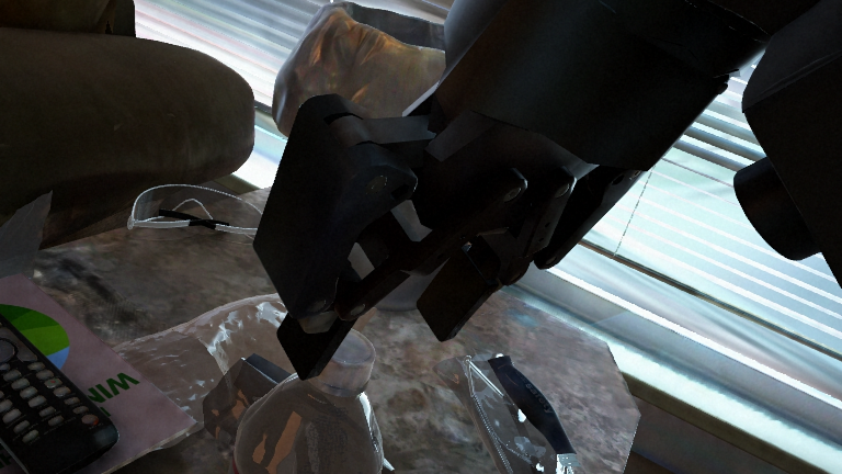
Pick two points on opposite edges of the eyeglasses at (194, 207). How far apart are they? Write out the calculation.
Actual size ~ 12.8 cm
Endpoints: (133, 205), (259, 211)
Apparent size = sqrt((259 - 133)**2 + (211 - 205)**2) = 126 px
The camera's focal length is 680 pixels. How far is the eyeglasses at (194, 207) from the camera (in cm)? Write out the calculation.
Depth = focal length * actual size / apparent size = 680 * 12.8 / 126 = 69.1 cm
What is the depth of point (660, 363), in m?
0.903
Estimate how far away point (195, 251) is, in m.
0.695
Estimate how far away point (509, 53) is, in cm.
16.0
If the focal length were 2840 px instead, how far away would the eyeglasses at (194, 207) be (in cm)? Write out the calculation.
Depth = focal length * actual size / apparent size = 2840 * 12.8 / 126 = 288.5 cm
